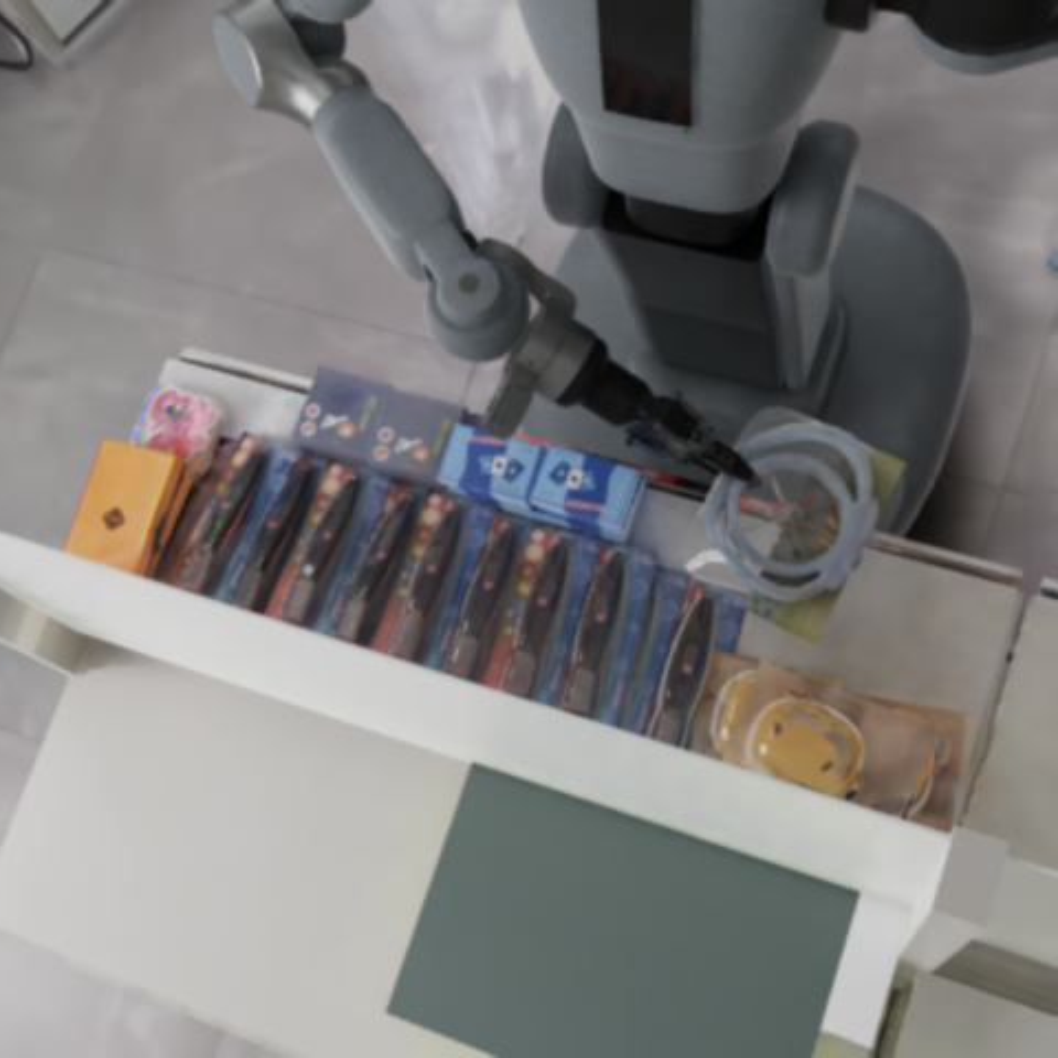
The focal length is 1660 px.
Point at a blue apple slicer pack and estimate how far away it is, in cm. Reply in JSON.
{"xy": [816, 534], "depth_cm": 148.1}
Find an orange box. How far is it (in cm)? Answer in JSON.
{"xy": [126, 488], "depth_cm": 170.1}
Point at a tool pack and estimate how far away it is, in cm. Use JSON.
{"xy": [404, 516], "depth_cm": 164.8}
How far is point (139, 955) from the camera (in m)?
1.67
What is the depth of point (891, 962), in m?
1.41
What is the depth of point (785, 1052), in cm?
141.1
